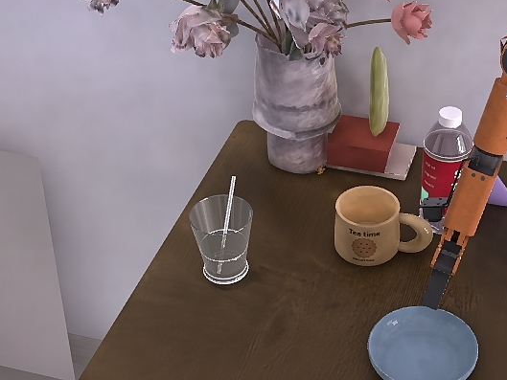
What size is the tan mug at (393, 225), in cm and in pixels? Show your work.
True size: about 13.2 cm
Endpoints: (334, 225), (430, 225)
Apparent size = 430 - 334 = 96 px
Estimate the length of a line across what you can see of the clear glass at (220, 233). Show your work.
True size: about 12.3 cm
Endpoints: (220, 194), (220, 284)
Apparent size = 284 - 194 = 90 px
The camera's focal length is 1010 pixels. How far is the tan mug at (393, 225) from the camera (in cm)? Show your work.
Depth = focal length * true size / apparent size = 1010 * 13.2 / 96 = 138.9 cm
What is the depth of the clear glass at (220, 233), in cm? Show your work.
Depth = focal length * true size / apparent size = 1010 * 12.3 / 90 = 138.0 cm
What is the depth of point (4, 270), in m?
2.072
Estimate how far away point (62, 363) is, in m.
2.174
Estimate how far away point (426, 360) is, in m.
1.275
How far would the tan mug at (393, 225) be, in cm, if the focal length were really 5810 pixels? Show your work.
Depth = focal length * true size / apparent size = 5810 * 13.2 / 96 = 798.9 cm
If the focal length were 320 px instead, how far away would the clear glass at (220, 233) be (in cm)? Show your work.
Depth = focal length * true size / apparent size = 320 * 12.3 / 90 = 43.7 cm
